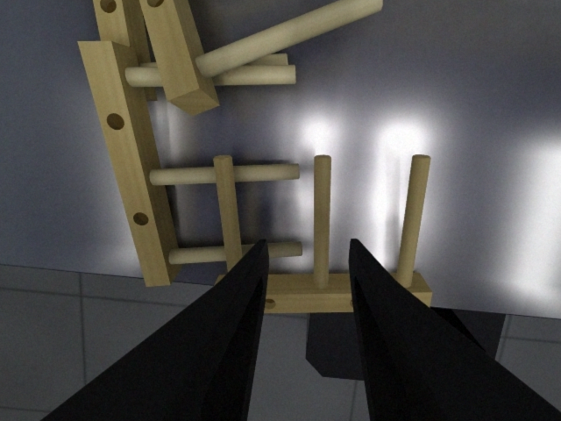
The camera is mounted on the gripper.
The distance separating the surface at column 303, row 69 from the fingertips is 10.6 cm.
Along the tool axis, the surface at column 308, row 55 sits beyond the tool tip by 8.8 cm.
Viewed through the wrist-mounted camera, the surface at column 308, row 55 is displaced vertically from the gripper's boresight by 7.0 cm up.
